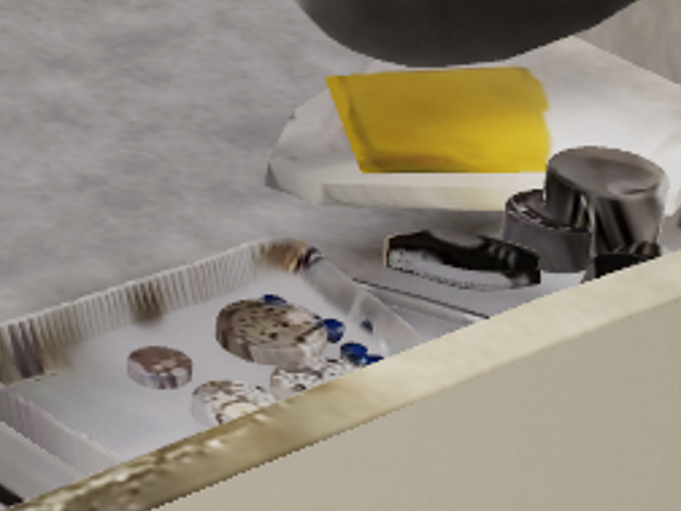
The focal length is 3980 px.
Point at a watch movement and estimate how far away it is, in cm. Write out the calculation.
Pixel: (260, 320)
Opposite edges: (216, 329), (345, 329)
Size in pixels = 345 - 216 = 129 px
Physical size ≈ 4.0 cm
Distance = focal length * physical size / size in pixels = 3980 * 4.0 / 129 = 123.4 cm
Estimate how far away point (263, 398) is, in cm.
114.8
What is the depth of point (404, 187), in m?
1.282
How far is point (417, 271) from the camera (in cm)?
123.6
